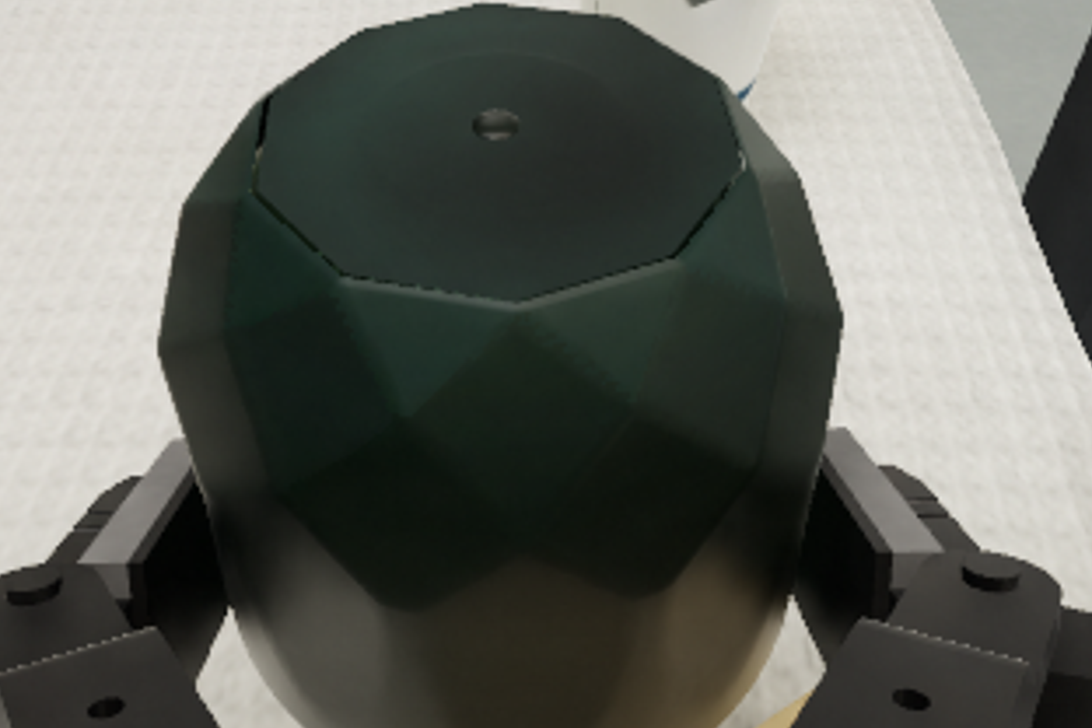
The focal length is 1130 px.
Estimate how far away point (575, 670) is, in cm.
10.8
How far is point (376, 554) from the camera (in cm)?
9.8
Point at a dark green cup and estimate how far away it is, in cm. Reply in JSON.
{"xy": [362, 334], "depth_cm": 9.2}
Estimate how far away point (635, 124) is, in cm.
10.6
